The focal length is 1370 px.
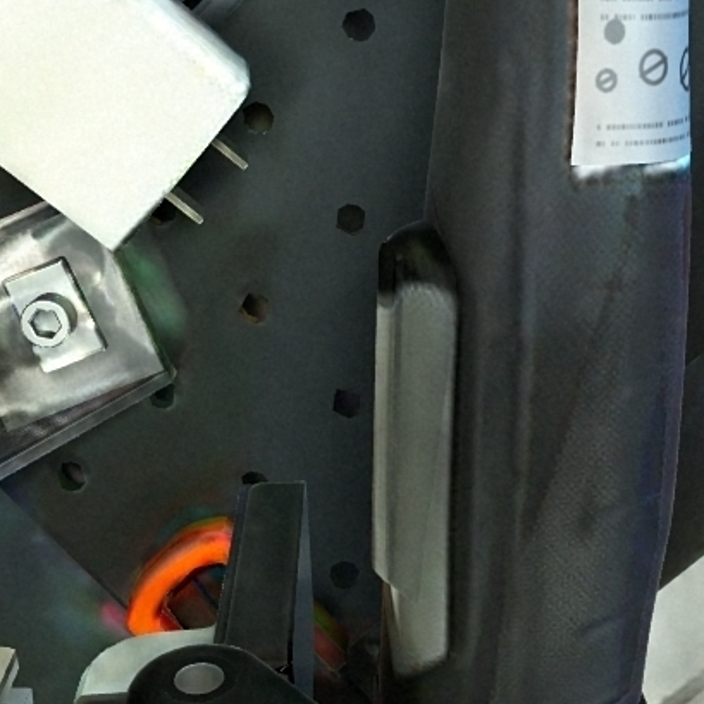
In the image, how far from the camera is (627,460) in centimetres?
21.9

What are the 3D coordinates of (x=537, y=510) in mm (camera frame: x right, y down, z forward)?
(30, 25, 219)

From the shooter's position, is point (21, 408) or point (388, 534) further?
point (21, 408)

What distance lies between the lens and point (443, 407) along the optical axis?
0.218 metres

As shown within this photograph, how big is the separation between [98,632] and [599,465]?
125 mm

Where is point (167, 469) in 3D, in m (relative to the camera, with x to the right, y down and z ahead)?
(-0.036, 0.023, 0.269)

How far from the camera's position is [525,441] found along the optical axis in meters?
0.214

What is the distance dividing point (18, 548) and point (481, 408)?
12.0 cm

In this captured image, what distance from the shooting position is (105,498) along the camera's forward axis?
271 millimetres

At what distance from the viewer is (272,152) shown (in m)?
0.251

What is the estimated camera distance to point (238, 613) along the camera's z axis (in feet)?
0.422

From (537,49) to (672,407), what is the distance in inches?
2.53

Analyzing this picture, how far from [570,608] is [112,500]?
0.310 ft

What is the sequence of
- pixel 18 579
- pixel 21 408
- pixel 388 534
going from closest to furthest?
pixel 388 534, pixel 21 408, pixel 18 579

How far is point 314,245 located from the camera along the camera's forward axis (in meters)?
0.255

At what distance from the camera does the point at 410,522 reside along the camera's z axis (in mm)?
227
